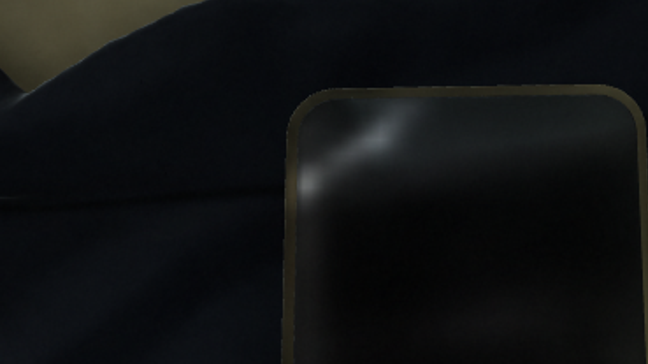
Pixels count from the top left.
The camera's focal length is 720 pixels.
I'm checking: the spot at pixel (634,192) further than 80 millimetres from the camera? Yes
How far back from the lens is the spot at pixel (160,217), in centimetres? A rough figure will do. 23 centimetres
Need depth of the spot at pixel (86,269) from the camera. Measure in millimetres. 231 millimetres
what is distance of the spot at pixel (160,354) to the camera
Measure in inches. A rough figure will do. 9 inches
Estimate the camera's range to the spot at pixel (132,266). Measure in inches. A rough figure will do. 9 inches
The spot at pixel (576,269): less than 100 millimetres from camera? No
